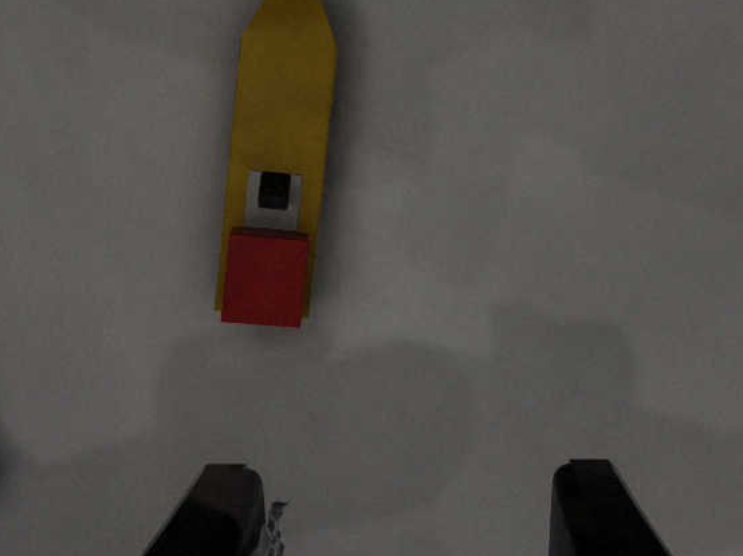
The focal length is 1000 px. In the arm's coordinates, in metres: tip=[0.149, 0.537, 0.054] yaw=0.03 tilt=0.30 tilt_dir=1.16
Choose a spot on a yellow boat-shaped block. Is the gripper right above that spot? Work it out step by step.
Yellow boat-shaped block: pixel (272, 192)
Spot straight below the gripper: (363, 349)
Error right in the picture ≈ -0.015 m
Error up in the picture ≈ 0.031 m
Picture right, in the arm's axes = (cos(yaw), sin(yaw)) = (cos(0.03), sin(0.03)) = (1.000, 0.030)
Picture up, in the arm's axes = (-sin(yaw), cos(yaw)) = (-0.030, 1.000)
Move = error right · picture right + error up · picture up = -0.015 · (1.000, 0.030) + 0.031 · (-0.030, 1.000) = (-0.016, 0.031) m
Target = tip + move = (0.149, 0.537) + (-0.016, 0.031) = (0.133, 0.568) m
Distance to move = √((-0.016)² + 0.031²) = 0.035 m
Lined up (within 0.02 m)? 0.035 ≥ 0.02, so no
